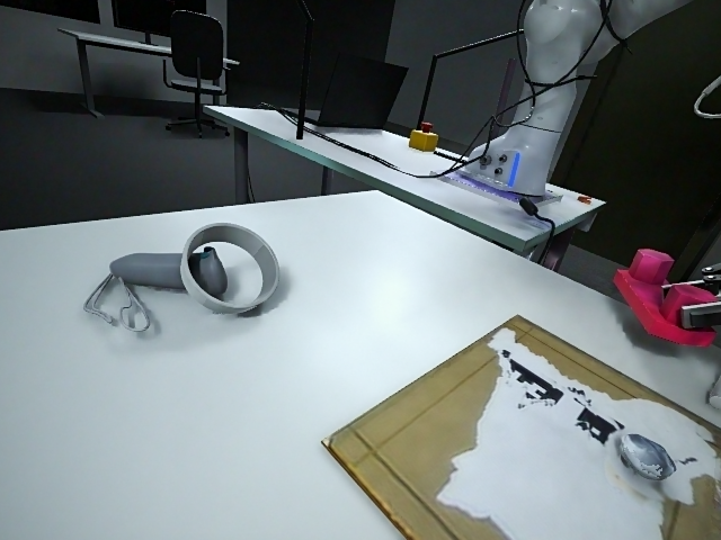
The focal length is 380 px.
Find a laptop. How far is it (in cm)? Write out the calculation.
Pixel: (367, 107)
Opposite edges: (348, 128), (364, 57)
Size in pixels = √((364 - 348)² + (128 - 57)²) = 73 px
True size ≈ 24.3 cm
Depth = focal length · true size / size in pixels = 380 · 24.3 / 73 = 126.5 cm
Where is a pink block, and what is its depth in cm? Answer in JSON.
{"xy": [644, 299], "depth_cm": 42.9}
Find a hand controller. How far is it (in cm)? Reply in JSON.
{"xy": [198, 279], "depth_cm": 35.4}
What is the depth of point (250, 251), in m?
0.394
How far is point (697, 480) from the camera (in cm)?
28.0
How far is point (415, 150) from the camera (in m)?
1.249
